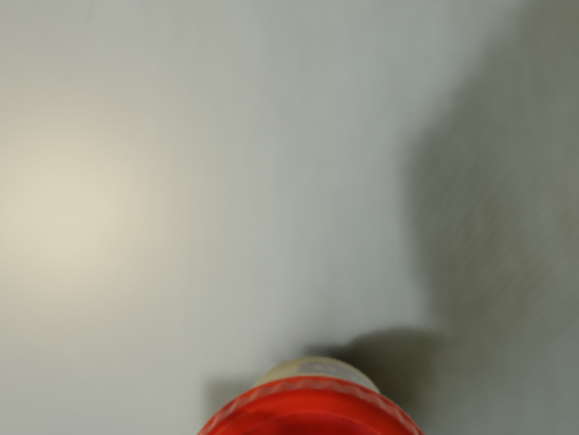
What depth would a depth sensor at the camera report for the surface at (111, 211)? Answer in a sentence.
Answer:
From the viewpoint of this photo, the surface at (111, 211) is 19.2 cm away.
The surface at (80, 19) is how far from the camera? Answer in a sentence.
Answer:
The estimated depth of the surface at (80, 19) from the camera is 19.1 cm.
i need the depth for the surface at (398, 116)
Answer in a sentence.
Answer:
From the viewpoint of this photo, the surface at (398, 116) is 18.6 cm away.
What distance is the surface at (481, 359) from the camera at? Answer in a sentence.
Answer:
Measured from the camera, the surface at (481, 359) is 18.7 cm away.
Report the point-to-point distance between the surface at (80, 19) and the surface at (111, 211). Answer in a sentence.
Answer:
The distance from the surface at (80, 19) to the surface at (111, 211) is 4.9 cm.
From where this photo was taken, how far away is the surface at (208, 21)? Answer in a sentence.
Answer:
The photo places the surface at (208, 21) at a depth of 18.9 cm.
